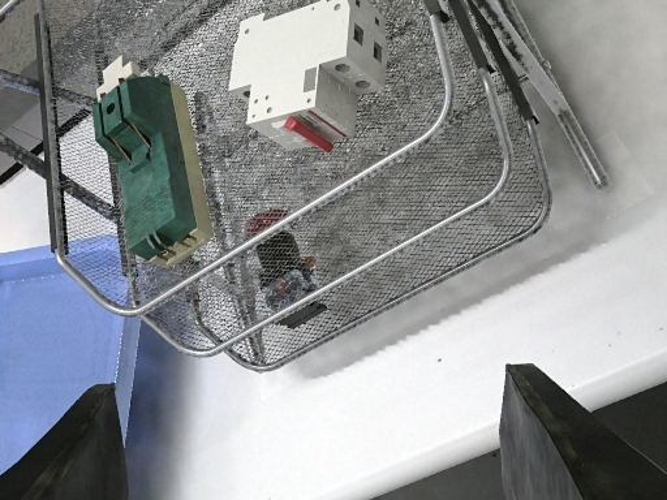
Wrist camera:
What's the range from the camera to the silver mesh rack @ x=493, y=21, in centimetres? 43.6
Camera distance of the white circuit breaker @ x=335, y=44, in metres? 0.375
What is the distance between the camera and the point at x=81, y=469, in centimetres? 10.3
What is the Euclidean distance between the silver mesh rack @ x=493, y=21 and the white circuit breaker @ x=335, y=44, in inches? 4.4
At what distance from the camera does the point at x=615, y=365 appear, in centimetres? 44.6
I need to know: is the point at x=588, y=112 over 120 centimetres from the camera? no
